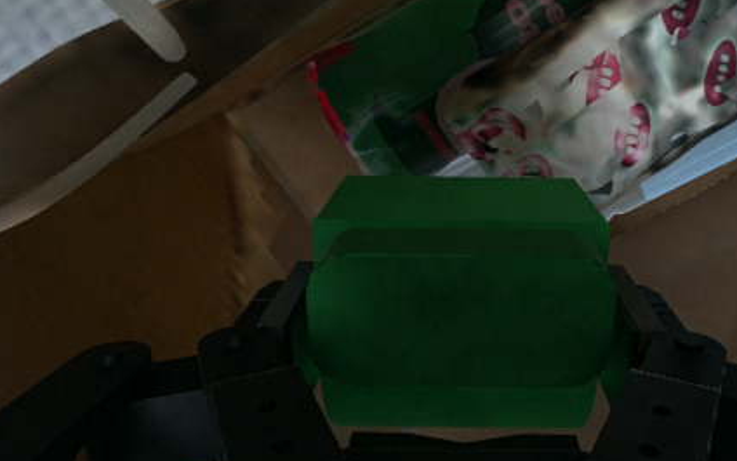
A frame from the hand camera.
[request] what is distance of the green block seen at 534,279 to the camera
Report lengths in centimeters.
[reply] 11.7 cm
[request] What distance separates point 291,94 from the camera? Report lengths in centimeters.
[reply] 31.2 cm
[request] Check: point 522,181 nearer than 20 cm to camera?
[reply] Yes
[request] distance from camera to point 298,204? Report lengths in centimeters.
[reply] 33.2 cm
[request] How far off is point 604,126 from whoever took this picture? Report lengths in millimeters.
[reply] 208 mm
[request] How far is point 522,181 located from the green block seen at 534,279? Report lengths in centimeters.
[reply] 5.2 cm
